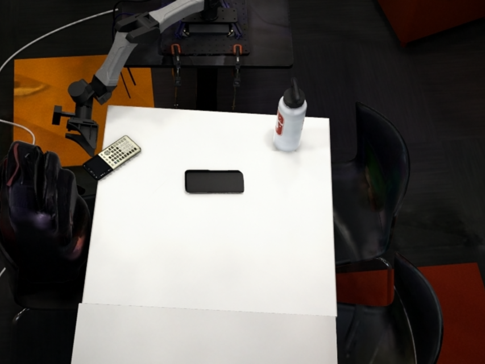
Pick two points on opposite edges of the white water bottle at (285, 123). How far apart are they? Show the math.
Actual size: about 9.0 cm
Opposite edges: (275, 122), (302, 126)
Apparent size = sqrt((302 - 275)^2 + (126 - 122)^2) = 27 px
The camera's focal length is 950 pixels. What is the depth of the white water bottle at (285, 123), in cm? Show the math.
Distance = focal length * actual size / apparent size = 950 * 9.0 / 27 = 316.7 cm
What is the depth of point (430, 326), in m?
2.83
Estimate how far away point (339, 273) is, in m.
3.76
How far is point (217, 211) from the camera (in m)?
3.03
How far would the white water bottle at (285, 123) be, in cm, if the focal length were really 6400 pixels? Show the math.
Distance = focal length * actual size / apparent size = 6400 * 9.0 / 27 = 2133.3 cm
